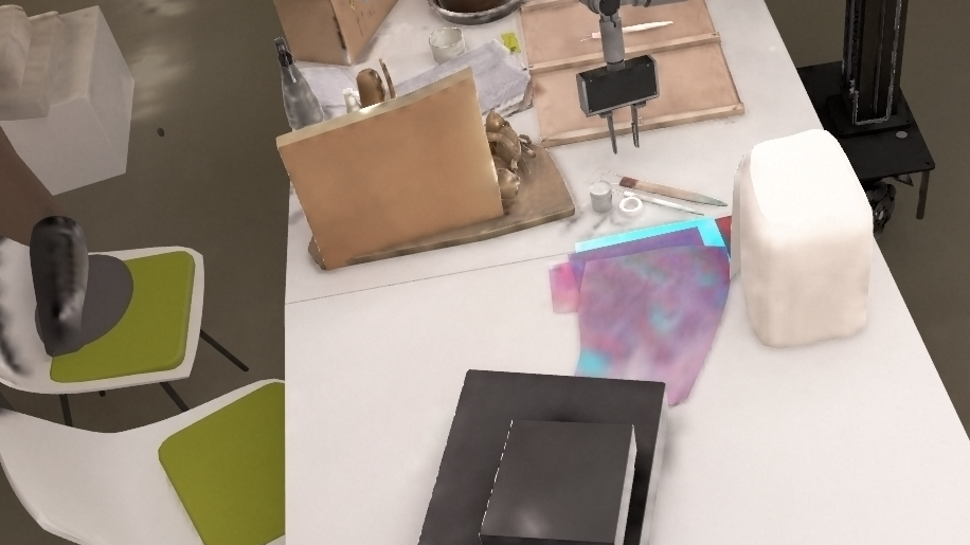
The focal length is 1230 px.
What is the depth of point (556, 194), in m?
2.595
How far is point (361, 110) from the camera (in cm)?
231.2
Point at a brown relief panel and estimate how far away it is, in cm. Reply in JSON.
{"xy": [399, 163], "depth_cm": 240.2}
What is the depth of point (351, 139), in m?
2.324
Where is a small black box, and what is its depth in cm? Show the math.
Location: (564, 513)
Opposite edges: (491, 492), (629, 502)
Size in the image = √((629 - 491)² + (502 - 492)²) = 138 px
Real size ≈ 21.4 cm
Distance = focal length · real size / size in the image = 1230 · 21.4 / 138 = 190.7 cm
